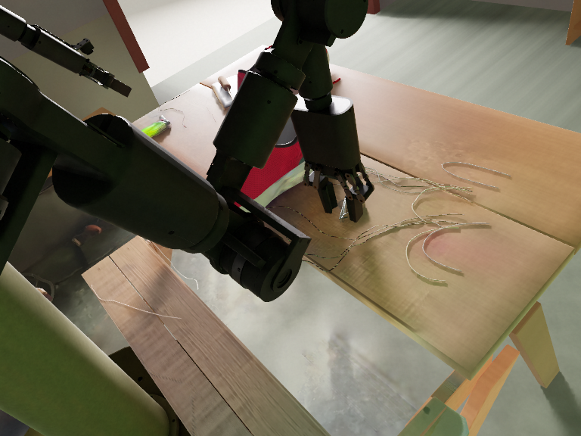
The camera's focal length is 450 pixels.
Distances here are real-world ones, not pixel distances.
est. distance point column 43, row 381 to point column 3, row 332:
11.4 centimeters
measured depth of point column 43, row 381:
66.1 centimeters
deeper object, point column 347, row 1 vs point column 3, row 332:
Point column 3, row 332
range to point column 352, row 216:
72.5 centimeters
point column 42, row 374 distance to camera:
65.6 centimeters
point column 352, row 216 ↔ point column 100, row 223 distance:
170.6 centimeters
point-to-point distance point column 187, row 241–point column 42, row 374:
43.6 centimeters
